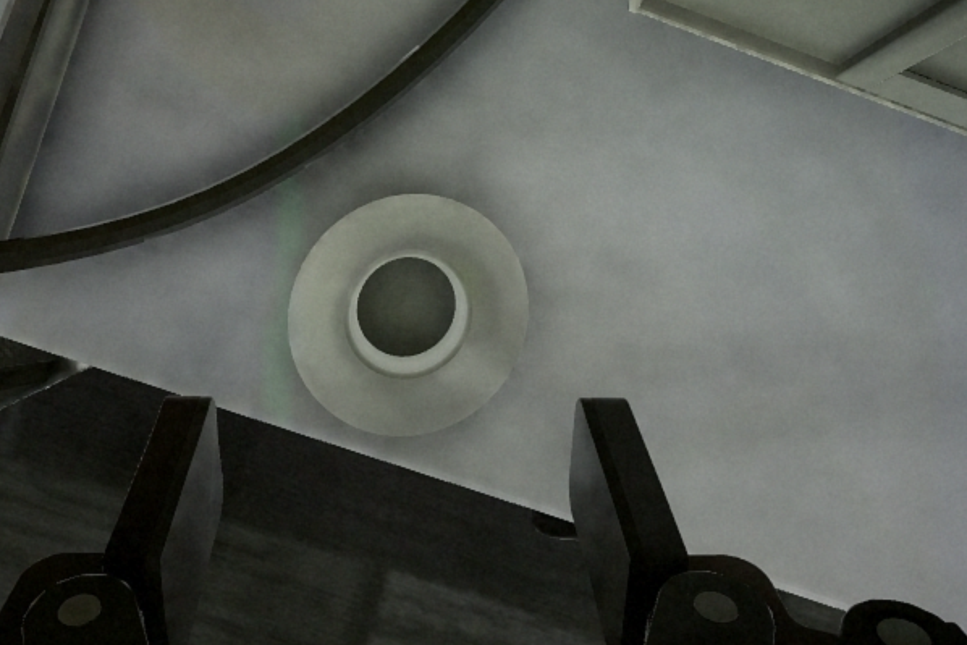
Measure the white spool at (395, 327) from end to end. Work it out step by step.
Actual size ≈ 4.5 cm
Opposite edges: (320, 403), (496, 227)
Apparent size = sqrt((496 - 320)^2 + (403 - 227)^2) = 249 px
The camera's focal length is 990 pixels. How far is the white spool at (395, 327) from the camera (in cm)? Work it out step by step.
Distance = focal length * actual size / apparent size = 990 * 4.5 / 249 = 17.9 cm
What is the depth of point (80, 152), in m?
0.215
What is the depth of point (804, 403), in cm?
21.0
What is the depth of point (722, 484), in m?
0.209
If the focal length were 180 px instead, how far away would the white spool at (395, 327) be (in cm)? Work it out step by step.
Distance = focal length * actual size / apparent size = 180 * 4.5 / 249 = 3.3 cm
